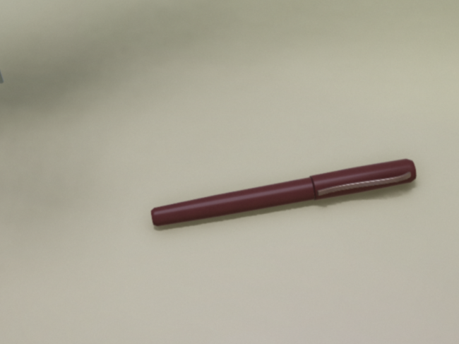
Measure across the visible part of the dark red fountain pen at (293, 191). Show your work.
Real span ≈ 13.9 cm
Opposite edges: (151, 217), (415, 169)
Apparent span = √((415 − 151)² + (217 − 169)²) = 268 px
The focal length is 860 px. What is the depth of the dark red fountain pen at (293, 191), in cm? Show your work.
Depth = focal length × real span ÷ apparent span = 860 × 13.9 ÷ 268 = 44.6 cm
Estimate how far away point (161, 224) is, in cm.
44.0
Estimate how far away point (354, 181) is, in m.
0.45
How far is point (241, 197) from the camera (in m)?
0.44
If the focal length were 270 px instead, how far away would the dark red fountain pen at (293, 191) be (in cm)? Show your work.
Depth = focal length × real span ÷ apparent span = 270 × 13.9 ÷ 268 = 14.0 cm
